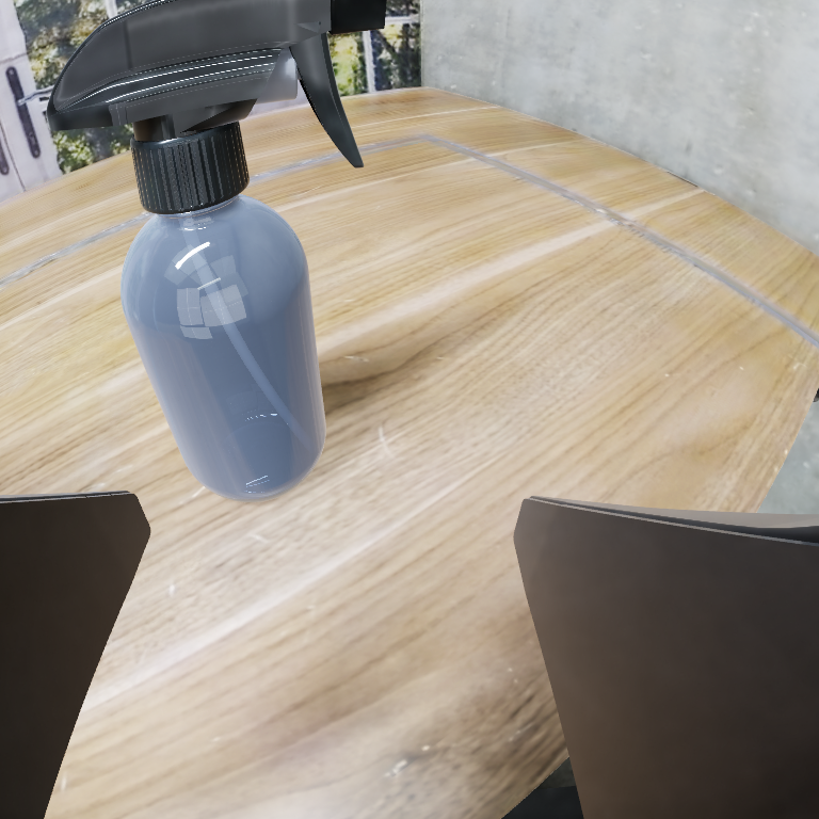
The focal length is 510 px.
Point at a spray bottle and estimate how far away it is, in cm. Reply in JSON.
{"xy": [223, 328], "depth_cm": 13.3}
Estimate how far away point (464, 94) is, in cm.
72.9
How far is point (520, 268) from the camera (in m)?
0.33
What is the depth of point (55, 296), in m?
0.32
